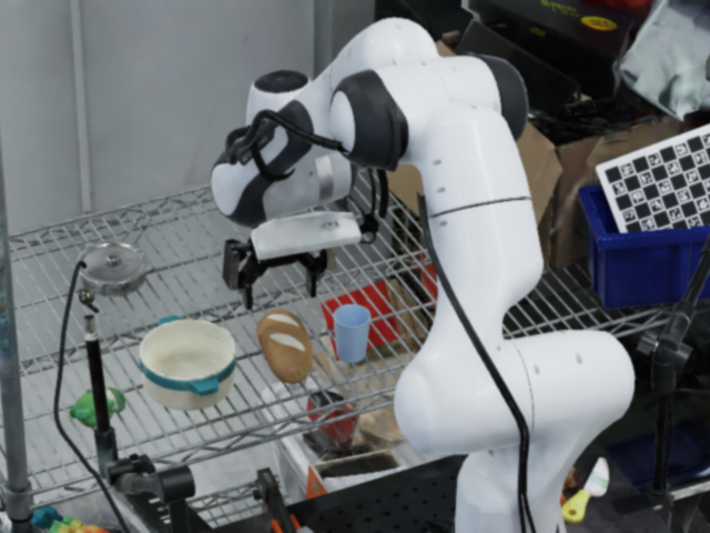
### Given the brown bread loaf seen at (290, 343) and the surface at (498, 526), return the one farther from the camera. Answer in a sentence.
Of the brown bread loaf seen at (290, 343) and the surface at (498, 526), the one with the larger depth is the brown bread loaf seen at (290, 343).

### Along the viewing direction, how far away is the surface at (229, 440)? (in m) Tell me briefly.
Measured from the camera, the surface at (229, 440) is 4.38m away.

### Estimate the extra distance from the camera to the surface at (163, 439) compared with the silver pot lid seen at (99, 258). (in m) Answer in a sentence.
The extra depth of the surface at (163, 439) over the silver pot lid seen at (99, 258) is 0.87m.

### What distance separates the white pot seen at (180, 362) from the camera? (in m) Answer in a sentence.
The estimated depth of the white pot seen at (180, 362) from the camera is 3.37m.

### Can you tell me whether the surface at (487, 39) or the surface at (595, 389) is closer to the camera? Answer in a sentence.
In the comparison between the surface at (487, 39) and the surface at (595, 389), the closer to the camera is the surface at (595, 389).

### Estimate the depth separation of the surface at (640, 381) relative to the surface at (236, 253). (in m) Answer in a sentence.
Taking the surface at (236, 253) as the reference, the surface at (640, 381) is farther away by 0.67m.

